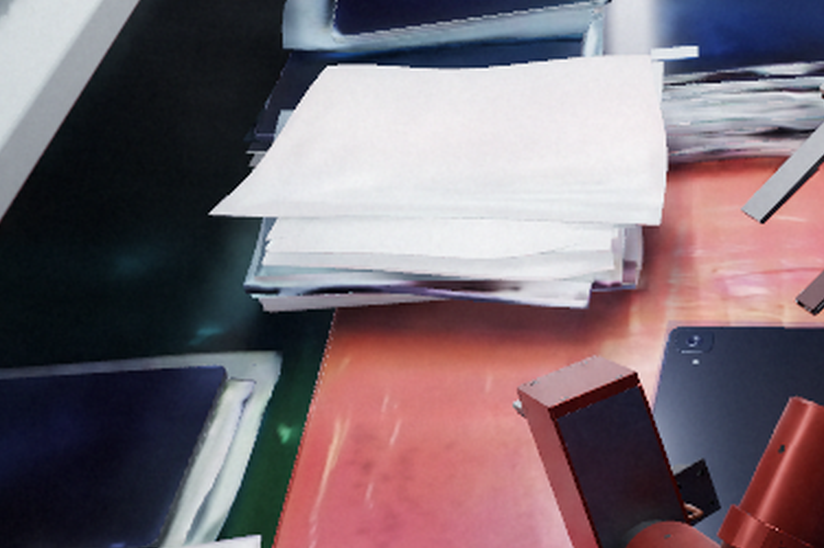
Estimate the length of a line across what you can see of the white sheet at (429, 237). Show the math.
Real size ≈ 22.2 cm
Endpoints: (284, 237), (582, 237)
Size in the image = 582 - 284 = 298 px
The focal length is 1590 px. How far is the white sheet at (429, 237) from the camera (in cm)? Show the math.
Depth = focal length · real size / size in the image = 1590 · 22.2 / 298 = 118.4 cm
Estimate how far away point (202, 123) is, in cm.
161.7
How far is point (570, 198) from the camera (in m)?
1.172
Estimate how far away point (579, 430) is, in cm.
68.7
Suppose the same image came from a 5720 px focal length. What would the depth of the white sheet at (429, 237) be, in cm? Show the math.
Depth = focal length · real size / size in the image = 5720 · 22.2 / 298 = 426.1 cm
